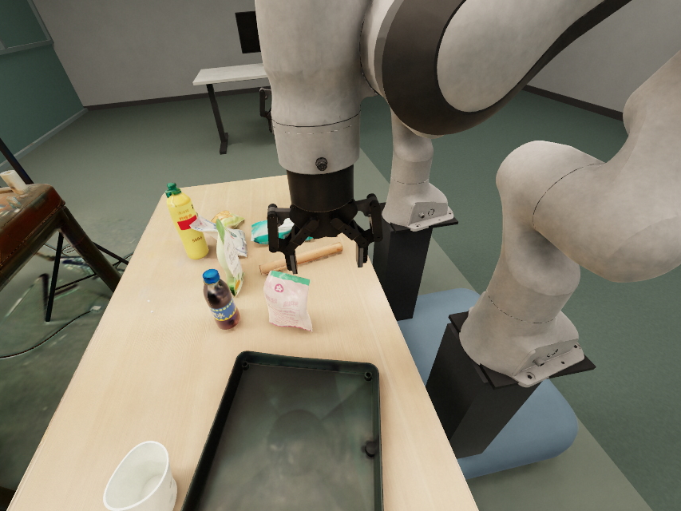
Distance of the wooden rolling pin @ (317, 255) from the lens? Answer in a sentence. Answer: It's about 85.1 centimetres away.
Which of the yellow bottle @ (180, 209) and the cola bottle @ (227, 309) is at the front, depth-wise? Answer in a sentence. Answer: The cola bottle is nearer.
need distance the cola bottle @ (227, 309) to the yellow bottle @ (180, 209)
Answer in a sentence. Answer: It's about 31.3 centimetres.
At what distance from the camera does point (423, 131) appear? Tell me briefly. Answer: 23.1 centimetres.
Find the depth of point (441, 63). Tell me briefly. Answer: About 18.2 centimetres.
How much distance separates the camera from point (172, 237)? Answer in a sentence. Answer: It's roughly 95.4 centimetres from the lens.
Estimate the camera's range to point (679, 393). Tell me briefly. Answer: 133.9 centimetres or so.
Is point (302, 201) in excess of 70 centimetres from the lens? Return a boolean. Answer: false
